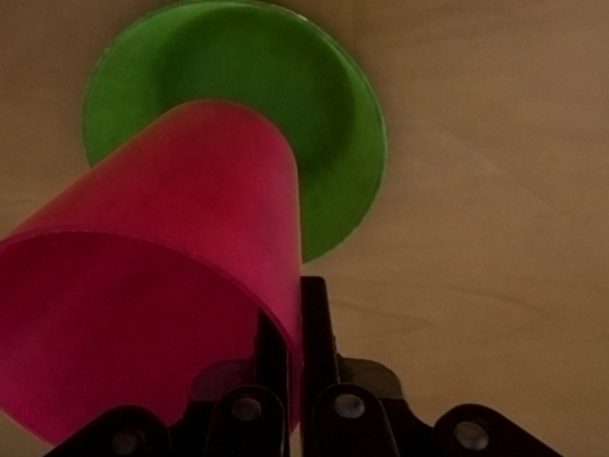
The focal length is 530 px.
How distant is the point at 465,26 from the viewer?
21.1cm

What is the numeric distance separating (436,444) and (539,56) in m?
0.183

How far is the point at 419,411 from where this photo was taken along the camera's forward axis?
0.357 meters

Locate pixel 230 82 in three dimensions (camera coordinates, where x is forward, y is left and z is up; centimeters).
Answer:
(23.2, 3.4, 6.7)

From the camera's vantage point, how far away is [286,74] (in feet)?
0.748

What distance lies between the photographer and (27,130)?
0.260m

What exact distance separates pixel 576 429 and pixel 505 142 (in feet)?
0.672

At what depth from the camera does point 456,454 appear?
86mm

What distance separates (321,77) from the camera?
22.7cm

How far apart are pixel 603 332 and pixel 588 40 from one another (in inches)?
6.48

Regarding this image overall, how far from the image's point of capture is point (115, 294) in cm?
16.7

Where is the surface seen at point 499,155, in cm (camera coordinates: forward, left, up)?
(24.6, -8.9, 3.5)

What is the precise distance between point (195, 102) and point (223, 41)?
67 millimetres

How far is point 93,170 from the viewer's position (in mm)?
125

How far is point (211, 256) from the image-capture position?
3.88 inches

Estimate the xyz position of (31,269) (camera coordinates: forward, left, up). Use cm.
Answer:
(13.6, 7.0, -1.0)

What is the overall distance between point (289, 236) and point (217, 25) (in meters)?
0.127
